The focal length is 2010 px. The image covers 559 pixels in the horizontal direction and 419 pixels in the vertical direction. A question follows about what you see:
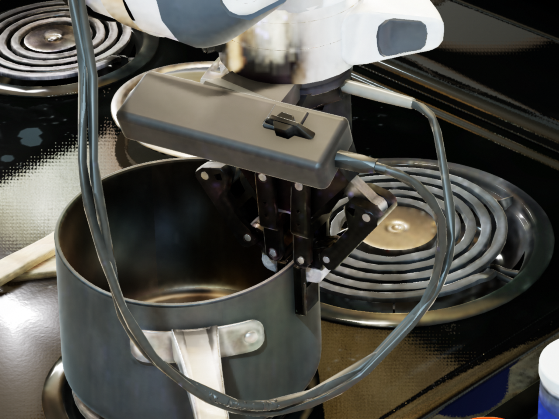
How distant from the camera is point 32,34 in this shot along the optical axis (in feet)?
5.943

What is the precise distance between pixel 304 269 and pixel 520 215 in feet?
1.086

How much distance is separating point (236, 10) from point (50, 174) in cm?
59.2

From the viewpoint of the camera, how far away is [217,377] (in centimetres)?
117.8

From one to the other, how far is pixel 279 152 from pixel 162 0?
11.5 centimetres

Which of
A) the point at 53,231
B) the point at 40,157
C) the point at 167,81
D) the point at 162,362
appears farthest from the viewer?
the point at 40,157

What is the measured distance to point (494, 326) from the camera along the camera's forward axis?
1.409 meters

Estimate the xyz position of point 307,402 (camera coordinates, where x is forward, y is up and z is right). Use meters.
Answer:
(1.118, -0.107, 0.015)

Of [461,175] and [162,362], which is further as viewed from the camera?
[461,175]

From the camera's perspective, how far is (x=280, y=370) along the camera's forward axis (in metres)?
1.285

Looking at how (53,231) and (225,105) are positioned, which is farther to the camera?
(53,231)

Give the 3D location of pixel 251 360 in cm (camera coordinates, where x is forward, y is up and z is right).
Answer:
(126.5, -9.5, -1.7)

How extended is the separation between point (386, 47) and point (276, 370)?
23.8 cm

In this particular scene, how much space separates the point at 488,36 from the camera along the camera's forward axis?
1.637m

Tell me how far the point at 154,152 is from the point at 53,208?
4.44 inches

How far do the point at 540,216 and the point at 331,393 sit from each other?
0.447 meters

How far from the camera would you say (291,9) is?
1.126 m

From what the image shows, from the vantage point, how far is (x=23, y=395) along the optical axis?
4.471ft

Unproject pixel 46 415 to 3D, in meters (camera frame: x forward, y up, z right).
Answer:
(1.339, -0.137, -0.155)

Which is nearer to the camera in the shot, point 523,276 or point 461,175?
point 523,276

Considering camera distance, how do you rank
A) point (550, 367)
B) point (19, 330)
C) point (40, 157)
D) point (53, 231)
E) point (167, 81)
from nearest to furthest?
point (167, 81), point (550, 367), point (19, 330), point (53, 231), point (40, 157)

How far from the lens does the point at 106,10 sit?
1.087 m

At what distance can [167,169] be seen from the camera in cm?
137.7
